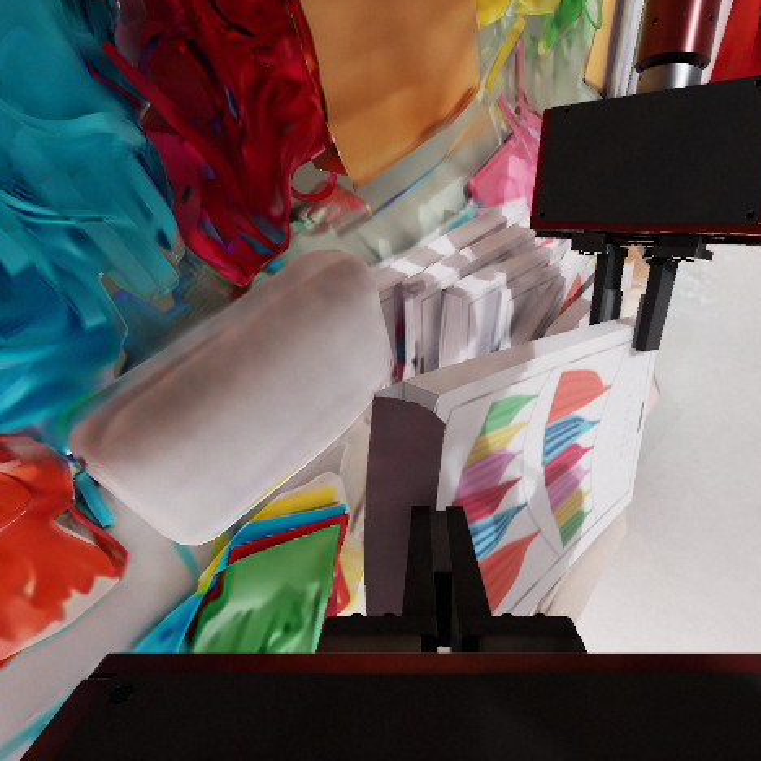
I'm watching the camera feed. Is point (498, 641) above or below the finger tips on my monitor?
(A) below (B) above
A
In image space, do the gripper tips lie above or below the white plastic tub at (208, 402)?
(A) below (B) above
A
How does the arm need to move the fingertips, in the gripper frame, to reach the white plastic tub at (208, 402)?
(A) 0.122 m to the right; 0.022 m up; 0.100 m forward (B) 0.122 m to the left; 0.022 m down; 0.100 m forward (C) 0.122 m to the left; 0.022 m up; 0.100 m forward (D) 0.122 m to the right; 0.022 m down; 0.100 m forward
C
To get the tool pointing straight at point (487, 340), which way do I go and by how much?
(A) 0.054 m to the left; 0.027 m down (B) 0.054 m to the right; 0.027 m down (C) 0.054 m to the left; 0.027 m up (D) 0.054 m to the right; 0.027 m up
D
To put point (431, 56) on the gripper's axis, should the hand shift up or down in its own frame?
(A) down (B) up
B
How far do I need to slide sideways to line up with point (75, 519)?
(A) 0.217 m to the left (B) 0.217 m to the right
A
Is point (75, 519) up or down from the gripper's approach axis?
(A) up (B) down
B
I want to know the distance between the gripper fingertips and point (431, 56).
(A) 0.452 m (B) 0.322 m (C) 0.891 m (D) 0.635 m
B
